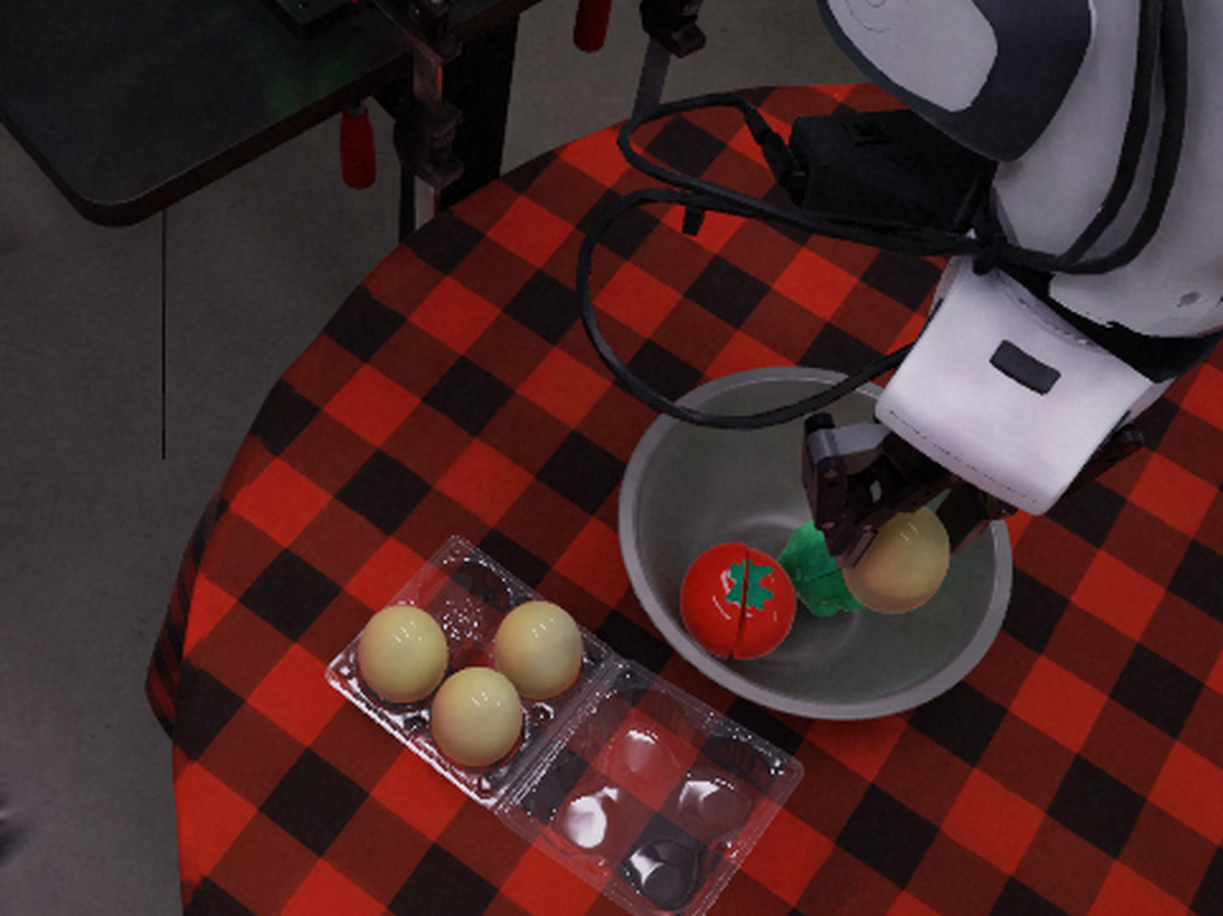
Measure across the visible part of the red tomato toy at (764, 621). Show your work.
Real size ≈ 5.1 cm
Opposite edges: (760, 656), (773, 560)
Apparent size = √((773 - 760)² + (656 - 560)²) = 97 px
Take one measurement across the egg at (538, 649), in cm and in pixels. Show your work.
Real size ≈ 4.6 cm
Opposite edges: (505, 616), (570, 682)
Apparent size = √((570 - 505)² + (682 - 616)²) = 93 px
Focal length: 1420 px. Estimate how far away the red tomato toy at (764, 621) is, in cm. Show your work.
Distance = focal length · real size / apparent size = 1420 · 5.1 / 97 = 74.7 cm
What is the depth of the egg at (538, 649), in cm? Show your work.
Distance = focal length · real size / apparent size = 1420 · 4.6 / 93 = 70.2 cm
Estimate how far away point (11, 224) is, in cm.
178.3
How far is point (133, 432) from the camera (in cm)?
165.9
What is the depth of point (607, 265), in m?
0.87
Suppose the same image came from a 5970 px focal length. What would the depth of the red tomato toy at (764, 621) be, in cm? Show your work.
Distance = focal length · real size / apparent size = 5970 · 5.1 / 97 = 313.9 cm
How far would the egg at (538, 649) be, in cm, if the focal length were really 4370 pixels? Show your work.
Distance = focal length · real size / apparent size = 4370 · 4.6 / 93 = 216.2 cm
